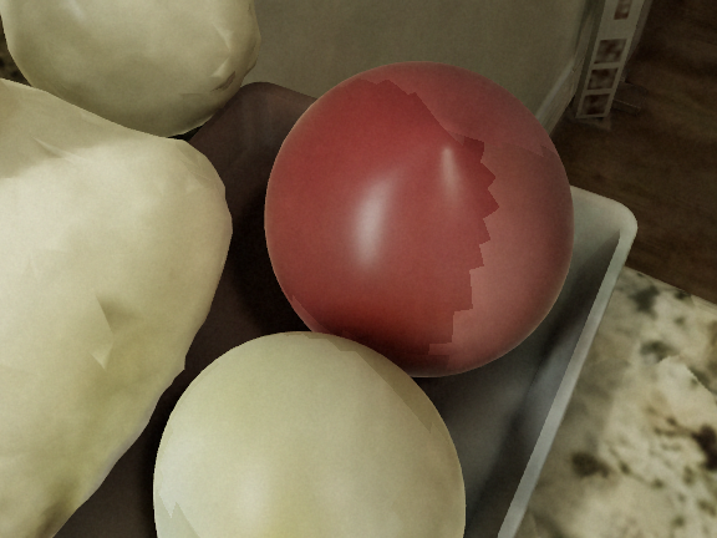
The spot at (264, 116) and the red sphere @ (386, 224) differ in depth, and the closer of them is the red sphere @ (386, 224).
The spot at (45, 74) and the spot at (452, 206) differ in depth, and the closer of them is the spot at (452, 206).
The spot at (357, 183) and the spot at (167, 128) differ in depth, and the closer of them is the spot at (357, 183).
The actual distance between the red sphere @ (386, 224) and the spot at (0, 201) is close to 9.6cm.
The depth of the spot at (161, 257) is 18.7cm.
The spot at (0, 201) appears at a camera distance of 17.2cm.
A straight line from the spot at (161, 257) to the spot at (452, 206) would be 8.0cm long.
